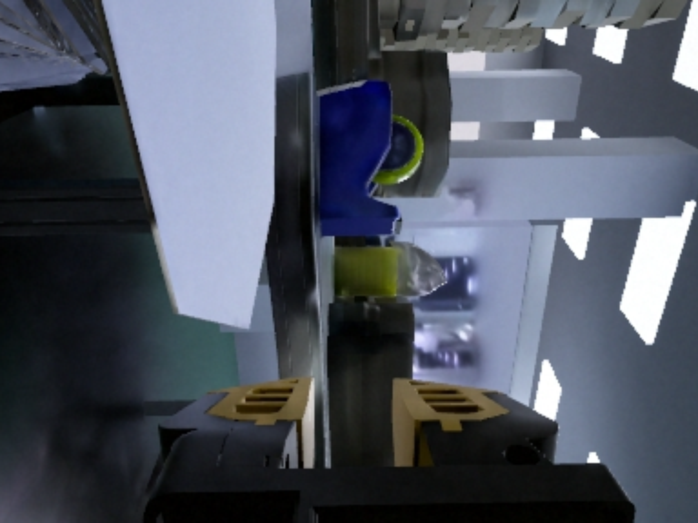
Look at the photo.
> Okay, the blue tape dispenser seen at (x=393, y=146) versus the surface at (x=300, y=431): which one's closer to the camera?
Closer: the surface at (x=300, y=431)
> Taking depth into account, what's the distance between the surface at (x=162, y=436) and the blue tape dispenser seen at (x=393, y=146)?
~28.0 inches
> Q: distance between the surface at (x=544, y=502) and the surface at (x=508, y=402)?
Around 1.9 inches.
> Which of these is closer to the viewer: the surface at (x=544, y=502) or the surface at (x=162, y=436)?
The surface at (x=544, y=502).
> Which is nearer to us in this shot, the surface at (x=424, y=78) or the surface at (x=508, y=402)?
The surface at (x=508, y=402), by the look of it.
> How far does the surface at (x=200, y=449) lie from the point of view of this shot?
3.7 inches.
